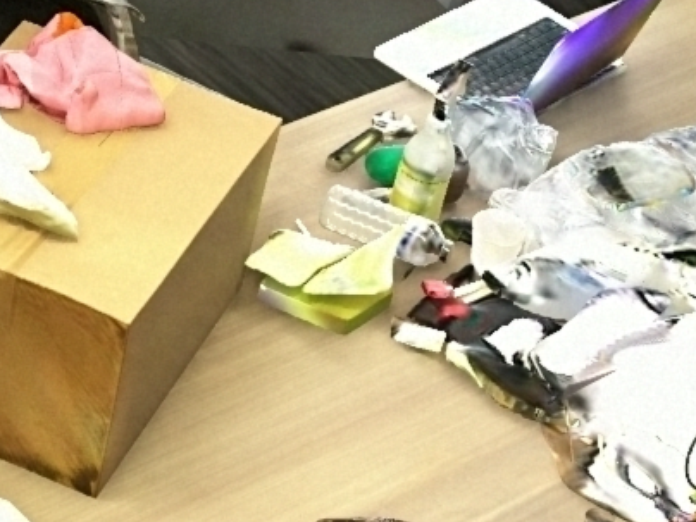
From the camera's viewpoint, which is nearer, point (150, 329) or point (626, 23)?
point (150, 329)

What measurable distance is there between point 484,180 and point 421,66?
0.275 meters

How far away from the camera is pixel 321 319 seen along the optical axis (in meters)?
4.173

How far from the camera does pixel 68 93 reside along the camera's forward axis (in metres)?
3.945

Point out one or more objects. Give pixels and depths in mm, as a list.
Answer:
- clear plastic bottle (374, 223): 4288 mm
- pink cloth (85, 66): 3960 mm

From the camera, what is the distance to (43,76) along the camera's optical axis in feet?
13.025

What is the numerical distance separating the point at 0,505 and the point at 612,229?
3.126ft

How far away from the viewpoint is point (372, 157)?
4.430 m

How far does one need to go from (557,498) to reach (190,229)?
555mm

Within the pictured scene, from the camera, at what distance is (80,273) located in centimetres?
374.8

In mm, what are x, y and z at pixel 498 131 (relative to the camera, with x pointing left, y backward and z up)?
(-200, -4455, 171)

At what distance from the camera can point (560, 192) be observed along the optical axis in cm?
431.6

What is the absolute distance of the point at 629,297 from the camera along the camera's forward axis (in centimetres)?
424.6

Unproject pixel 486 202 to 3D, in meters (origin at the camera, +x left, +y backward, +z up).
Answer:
(-0.184, -4.454, 0.078)

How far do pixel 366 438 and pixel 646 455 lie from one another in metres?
0.347

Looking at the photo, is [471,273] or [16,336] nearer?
[16,336]

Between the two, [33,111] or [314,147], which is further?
[314,147]

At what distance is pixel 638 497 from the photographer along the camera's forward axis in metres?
4.024
